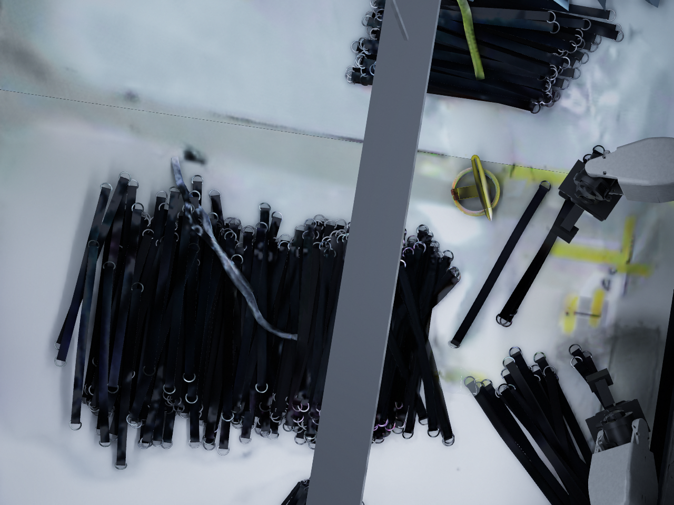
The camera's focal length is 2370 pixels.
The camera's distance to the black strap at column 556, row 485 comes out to 14.6 feet.
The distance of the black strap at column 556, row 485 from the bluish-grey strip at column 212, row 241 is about 2.6 feet.
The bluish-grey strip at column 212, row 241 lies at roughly 14.8 feet from the camera.
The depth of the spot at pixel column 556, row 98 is 14.8 feet.
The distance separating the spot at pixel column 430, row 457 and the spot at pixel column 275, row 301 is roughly 1.4 feet.
